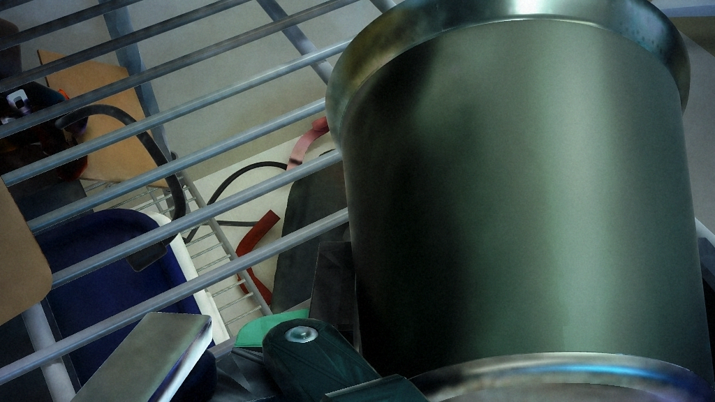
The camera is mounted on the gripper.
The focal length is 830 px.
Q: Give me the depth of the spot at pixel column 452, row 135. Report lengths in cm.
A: 14 cm.
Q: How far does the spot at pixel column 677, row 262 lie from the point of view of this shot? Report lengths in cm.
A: 13 cm.
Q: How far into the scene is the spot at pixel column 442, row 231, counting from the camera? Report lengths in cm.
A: 13 cm.
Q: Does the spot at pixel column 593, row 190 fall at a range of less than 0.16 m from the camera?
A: Yes.
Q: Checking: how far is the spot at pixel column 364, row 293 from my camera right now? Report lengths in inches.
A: 6 in.
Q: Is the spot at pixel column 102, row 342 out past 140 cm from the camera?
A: No.
